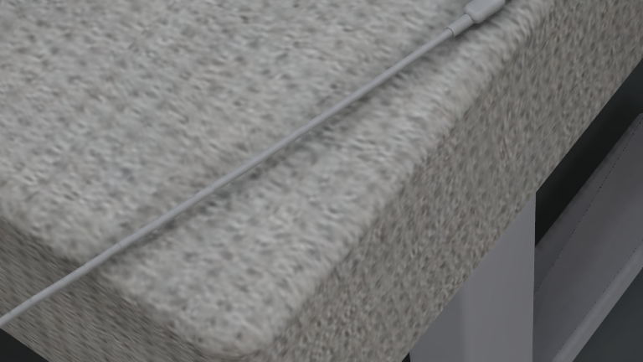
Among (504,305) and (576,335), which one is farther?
(576,335)

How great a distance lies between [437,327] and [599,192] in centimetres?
29.4

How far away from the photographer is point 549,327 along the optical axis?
4.595 feet

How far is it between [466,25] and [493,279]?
0.51m

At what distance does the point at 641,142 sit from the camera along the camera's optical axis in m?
1.48

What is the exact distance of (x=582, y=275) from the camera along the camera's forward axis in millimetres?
1422

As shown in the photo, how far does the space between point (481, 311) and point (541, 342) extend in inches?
8.24

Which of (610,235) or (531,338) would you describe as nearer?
(531,338)

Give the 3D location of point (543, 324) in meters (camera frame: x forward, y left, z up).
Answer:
(1.402, -0.163, -0.105)

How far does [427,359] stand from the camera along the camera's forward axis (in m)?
1.27

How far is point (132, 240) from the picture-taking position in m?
0.65

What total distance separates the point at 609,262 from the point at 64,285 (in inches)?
32.68

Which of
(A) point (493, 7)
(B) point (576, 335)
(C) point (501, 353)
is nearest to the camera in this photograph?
(A) point (493, 7)

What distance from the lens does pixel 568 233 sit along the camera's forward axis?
1.44 m

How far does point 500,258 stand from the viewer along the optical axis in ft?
3.85

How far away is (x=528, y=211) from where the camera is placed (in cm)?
117.6

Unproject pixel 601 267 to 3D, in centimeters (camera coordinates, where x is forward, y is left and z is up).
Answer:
(142.4, -20.8, -6.4)

